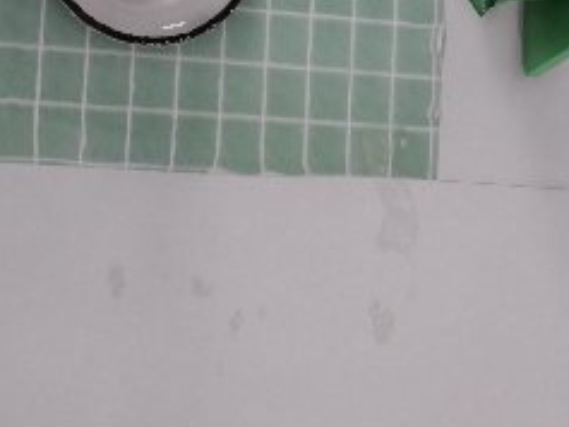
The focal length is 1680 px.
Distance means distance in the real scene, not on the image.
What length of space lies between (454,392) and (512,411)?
2.29 inches

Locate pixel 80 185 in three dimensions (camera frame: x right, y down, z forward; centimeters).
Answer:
(-17.1, -2.4, 144.8)

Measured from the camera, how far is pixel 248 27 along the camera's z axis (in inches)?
58.35

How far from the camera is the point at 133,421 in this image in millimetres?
1454

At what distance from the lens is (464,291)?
152.2cm

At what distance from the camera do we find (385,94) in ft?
4.949

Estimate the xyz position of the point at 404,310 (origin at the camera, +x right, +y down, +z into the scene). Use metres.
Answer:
(0.107, 0.087, 1.509)

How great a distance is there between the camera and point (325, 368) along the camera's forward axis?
4.894 feet

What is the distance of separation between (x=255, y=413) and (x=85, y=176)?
0.251m

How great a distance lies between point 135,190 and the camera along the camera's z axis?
57.41 inches

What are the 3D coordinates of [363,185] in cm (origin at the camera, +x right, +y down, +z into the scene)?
(7.1, -2.4, 150.3)

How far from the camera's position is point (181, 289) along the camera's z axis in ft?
4.807

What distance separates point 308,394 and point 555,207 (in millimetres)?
286

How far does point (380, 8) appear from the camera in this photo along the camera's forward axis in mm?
1510

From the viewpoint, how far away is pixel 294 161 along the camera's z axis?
148.9 centimetres
